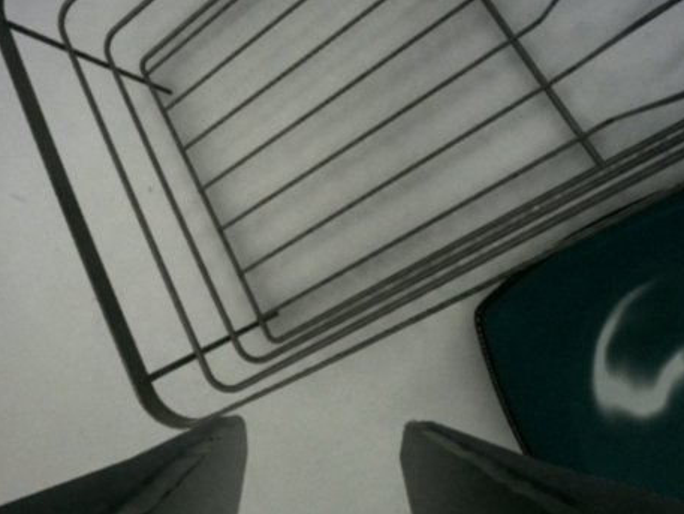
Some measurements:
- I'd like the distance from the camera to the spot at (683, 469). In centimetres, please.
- Roughly 22.5 cm.
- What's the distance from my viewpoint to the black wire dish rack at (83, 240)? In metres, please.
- Roughly 0.198 m.
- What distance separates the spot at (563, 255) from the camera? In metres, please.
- Roughly 0.232 m.
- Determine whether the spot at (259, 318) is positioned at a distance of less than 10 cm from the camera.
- No.
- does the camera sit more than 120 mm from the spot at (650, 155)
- Yes.
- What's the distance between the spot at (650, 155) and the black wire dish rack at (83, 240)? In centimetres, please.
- Roughly 24.0 cm.
